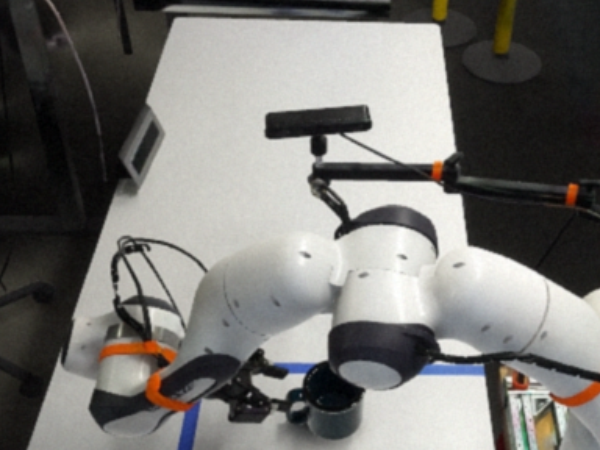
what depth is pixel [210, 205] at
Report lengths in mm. ~1860 mm
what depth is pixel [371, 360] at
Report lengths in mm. ~869 mm
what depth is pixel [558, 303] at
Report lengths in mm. ~896 mm
